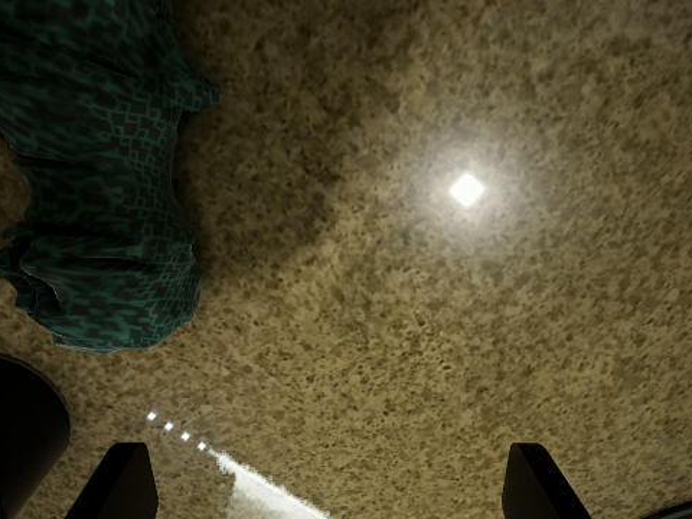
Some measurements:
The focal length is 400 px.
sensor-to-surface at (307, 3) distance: 168 millimeters
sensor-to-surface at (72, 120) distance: 131 millimeters
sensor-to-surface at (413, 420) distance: 251 millimeters
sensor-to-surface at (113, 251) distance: 146 millimeters
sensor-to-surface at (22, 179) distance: 186 millimeters
